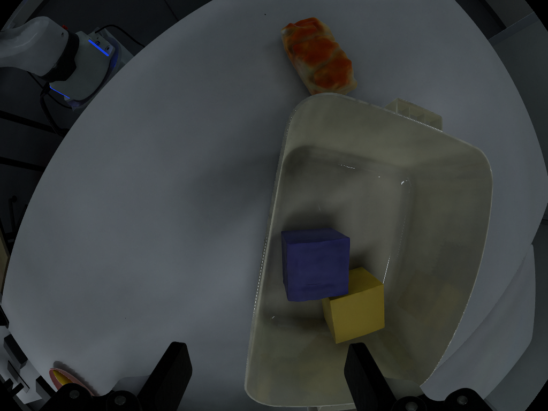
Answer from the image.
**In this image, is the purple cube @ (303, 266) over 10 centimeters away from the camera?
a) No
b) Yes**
b

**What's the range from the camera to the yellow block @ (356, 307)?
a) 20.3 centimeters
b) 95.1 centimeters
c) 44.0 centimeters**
a

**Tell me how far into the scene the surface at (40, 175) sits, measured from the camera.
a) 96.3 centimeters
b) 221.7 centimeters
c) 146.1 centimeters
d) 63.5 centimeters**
a

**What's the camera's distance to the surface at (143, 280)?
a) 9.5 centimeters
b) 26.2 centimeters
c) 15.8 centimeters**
b

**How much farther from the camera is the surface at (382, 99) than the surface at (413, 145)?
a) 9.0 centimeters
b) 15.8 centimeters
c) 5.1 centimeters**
a

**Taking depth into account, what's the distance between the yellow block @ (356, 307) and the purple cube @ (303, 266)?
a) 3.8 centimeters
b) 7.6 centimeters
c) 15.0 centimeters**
b

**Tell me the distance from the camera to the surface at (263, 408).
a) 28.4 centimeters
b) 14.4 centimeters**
a

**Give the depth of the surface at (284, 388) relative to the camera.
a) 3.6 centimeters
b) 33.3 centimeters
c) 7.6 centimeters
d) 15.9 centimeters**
d

